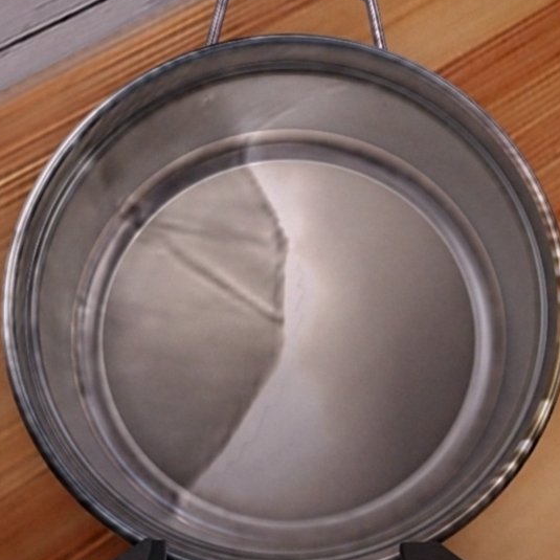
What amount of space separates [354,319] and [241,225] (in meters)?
0.032

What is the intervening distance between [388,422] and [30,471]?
0.240ft

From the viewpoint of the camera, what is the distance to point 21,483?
0.155 meters

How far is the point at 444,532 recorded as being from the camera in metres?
0.115

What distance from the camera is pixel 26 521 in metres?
0.153

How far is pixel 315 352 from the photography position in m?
0.156

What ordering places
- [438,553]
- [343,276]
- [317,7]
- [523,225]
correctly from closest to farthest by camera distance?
[438,553], [523,225], [343,276], [317,7]

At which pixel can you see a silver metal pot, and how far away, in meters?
[327, 268], 0.162 meters

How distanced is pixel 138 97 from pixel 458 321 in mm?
78

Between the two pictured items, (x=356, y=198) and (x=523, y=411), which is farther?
(x=356, y=198)

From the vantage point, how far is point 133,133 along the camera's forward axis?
149mm

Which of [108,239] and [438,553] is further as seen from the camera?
[108,239]

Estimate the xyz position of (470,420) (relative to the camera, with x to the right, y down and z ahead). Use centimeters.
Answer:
(3.7, 2.7, 14.9)

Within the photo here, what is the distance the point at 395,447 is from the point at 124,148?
79mm

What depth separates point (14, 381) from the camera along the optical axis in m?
0.124

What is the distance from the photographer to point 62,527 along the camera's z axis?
15.3 cm

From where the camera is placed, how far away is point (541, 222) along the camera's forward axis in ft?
0.442

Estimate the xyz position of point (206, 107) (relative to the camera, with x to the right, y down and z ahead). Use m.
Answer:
(-0.015, -0.035, 0.156)
